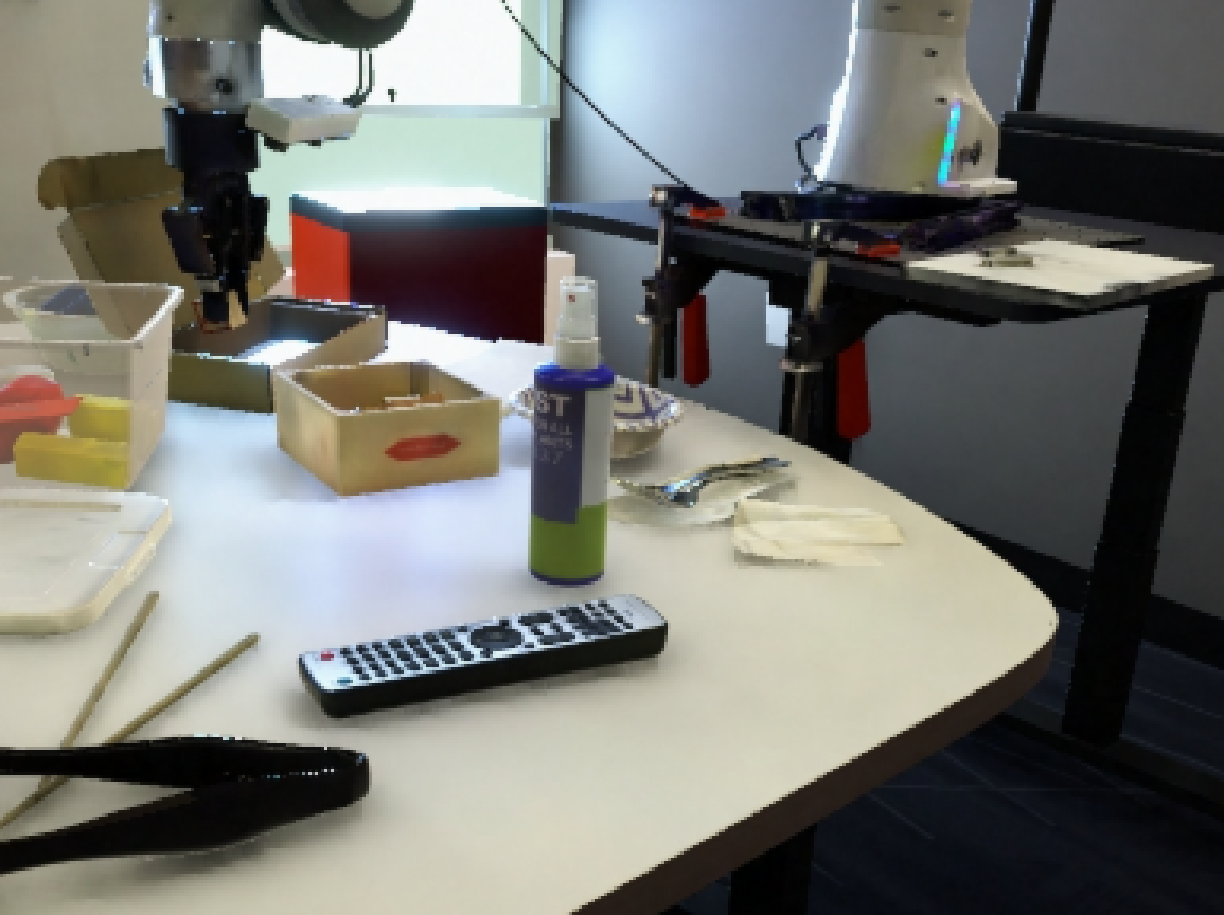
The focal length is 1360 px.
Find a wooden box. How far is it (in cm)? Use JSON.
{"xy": [376, 443], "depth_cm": 99.5}
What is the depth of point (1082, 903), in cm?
189.8
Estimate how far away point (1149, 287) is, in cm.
115.8
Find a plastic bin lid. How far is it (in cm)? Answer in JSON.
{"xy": [14, 582], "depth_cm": 79.7}
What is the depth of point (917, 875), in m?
1.929
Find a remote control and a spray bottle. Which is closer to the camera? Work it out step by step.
Remote control: pixel (643, 630), depth ≈ 77.6 cm
Spray bottle: pixel (570, 522), depth ≈ 85.8 cm
Compare the depths: 77.6 < 85.8
Closer: remote control
